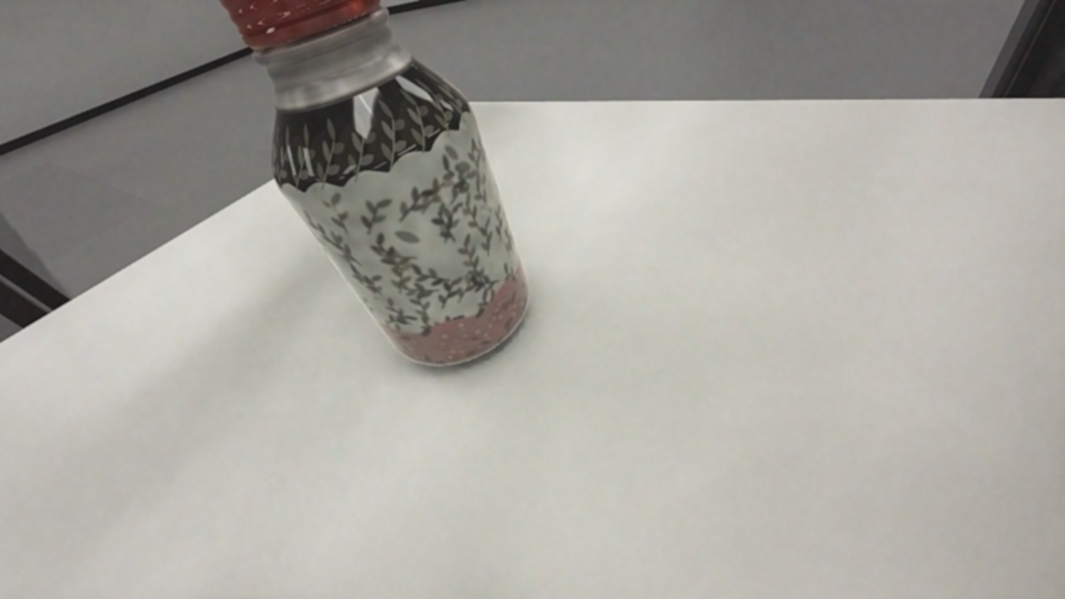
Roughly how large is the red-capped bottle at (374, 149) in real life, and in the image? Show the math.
True span ≈ 10.8 cm
Edge pixels: (332, 27), (450, 364)
Span in the image = √((450 − 332)² + (364 − 27)²) = 357 px
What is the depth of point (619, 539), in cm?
11.2
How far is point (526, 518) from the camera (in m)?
0.122
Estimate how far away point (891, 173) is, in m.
0.192
